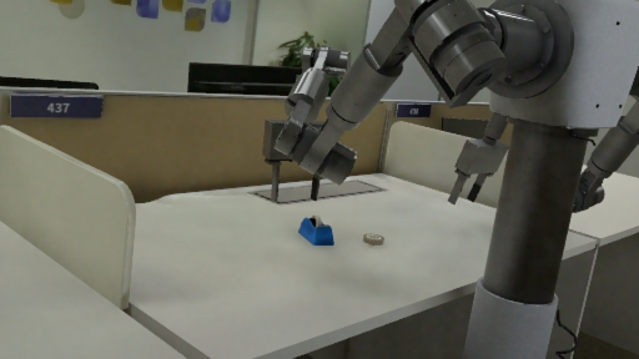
The distance between the lens and the blue tape dispenser seen at x=318, y=238 is 5.2 ft.
The estimated distance from point x=557, y=66 to the blue tape dispenser seen at x=318, y=238 is 2.3 ft.
Of point x=423, y=188 and point x=583, y=258, the one with the larger depth is point x=423, y=188.
